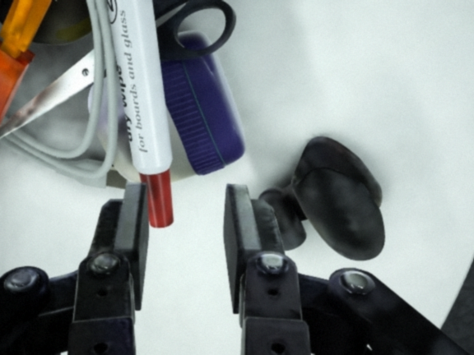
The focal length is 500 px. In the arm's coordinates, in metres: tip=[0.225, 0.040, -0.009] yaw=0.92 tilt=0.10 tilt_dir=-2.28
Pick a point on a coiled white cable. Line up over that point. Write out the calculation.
Coiled white cable: pixel (99, 173)
Where the gripper would land: (202, 112)
Gap right in the picture: about -0.054 m
Gap up in the picture: about -0.038 m
Picture right, in the arm's axes = (cos(yaw), sin(yaw)) = (cos(0.92), sin(0.92)) = (0.606, 0.796)
Picture up, in the arm's axes = (-sin(yaw), cos(yaw)) = (-0.796, 0.606)
Move = gap right * picture right + gap up * picture up = -0.054 * (0.606, 0.796) + (-0.038) * (-0.796, 0.606) = (-0.002, -0.066) m
Goal = tip + move = (0.225, 0.040) + (-0.002, -0.066) = (0.223, -0.026) m
Distance to move = sqrt((-0.002)^2 + (-0.066)^2) = 0.066 m
Lined up before the move (within 0.02 m)? 0.066 >= 0.02, so no
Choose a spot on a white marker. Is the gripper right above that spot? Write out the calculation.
White marker: pixel (146, 76)
Where the gripper would land: (202, 112)
Gap right in the picture: about -0.023 m
Gap up in the picture: about 0.022 m
Picture right, in the arm's axes = (cos(yaw), sin(yaw)) = (cos(0.92), sin(0.92)) = (0.606, 0.796)
Picture up, in the arm's axes = (-sin(yaw), cos(yaw)) = (-0.796, 0.606)
Move = gap right * picture right + gap up * picture up = -0.023 * (0.606, 0.796) + 0.022 * (-0.796, 0.606) = (-0.031, -0.005) m
Goal = tip + move = (0.225, 0.040) + (-0.031, -0.005) = (0.194, 0.035) m
Distance to move = sqrt((-0.031)^2 + (-0.005)^2) = 0.031 m
Lined up (within 0.02 m)? 0.031 >= 0.02, so no
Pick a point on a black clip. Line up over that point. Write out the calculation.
Black clip: pixel (354, 224)
Where the gripper would land: (202, 112)
Gap right in the picture: about 0.080 m
Gap up in the picture: about -0.060 m
Picture right, in the arm's axes = (cos(yaw), sin(yaw)) = (cos(0.92), sin(0.92)) = (0.606, 0.796)
Picture up, in the arm's axes = (-sin(yaw), cos(yaw)) = (-0.796, 0.606)
Move = gap right * picture right + gap up * picture up = 0.080 * (0.606, 0.796) + (-0.060) * (-0.796, 0.606) = (0.096, 0.027) m
Goal = tip + move = (0.225, 0.040) + (0.096, 0.027) = (0.321, 0.067) m
Distance to move = sqrt(0.096^2 + 0.027^2) = 0.100 m
Lined up before the move (within 0.02 m)? 0.100 >= 0.02, so no
